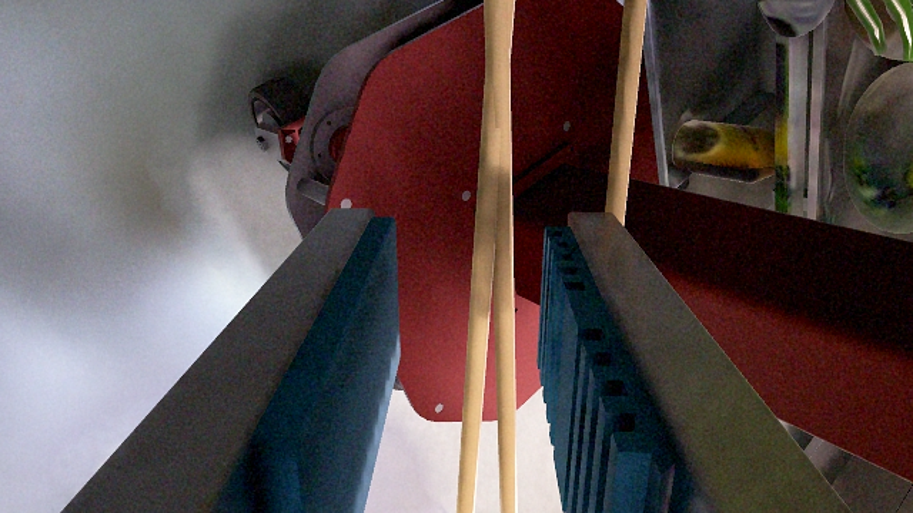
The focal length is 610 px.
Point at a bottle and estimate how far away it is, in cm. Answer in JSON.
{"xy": [743, 143], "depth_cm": 97.3}
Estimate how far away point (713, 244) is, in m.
0.565
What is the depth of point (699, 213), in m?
0.609
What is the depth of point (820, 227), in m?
0.542
